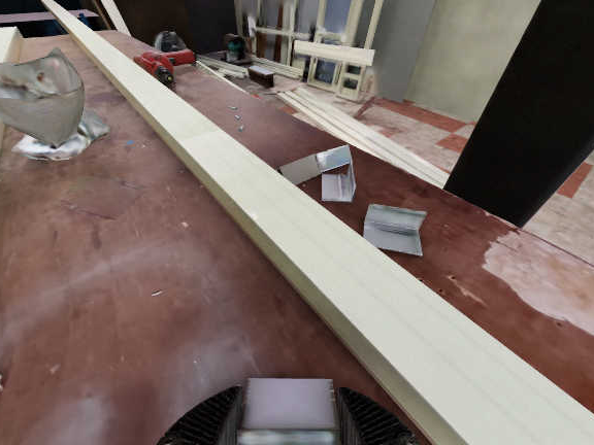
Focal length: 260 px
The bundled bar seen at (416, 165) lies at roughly 180.2 cm from the camera.
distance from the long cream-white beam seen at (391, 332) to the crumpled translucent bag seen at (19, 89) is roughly 54.5 cm
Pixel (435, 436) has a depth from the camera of 14.7 cm.
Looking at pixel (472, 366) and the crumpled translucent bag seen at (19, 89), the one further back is the crumpled translucent bag seen at (19, 89).
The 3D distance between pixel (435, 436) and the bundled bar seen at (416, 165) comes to 188.8 cm.
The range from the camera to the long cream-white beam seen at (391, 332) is 16.4 cm.
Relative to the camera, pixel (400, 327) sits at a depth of 16.7 cm.
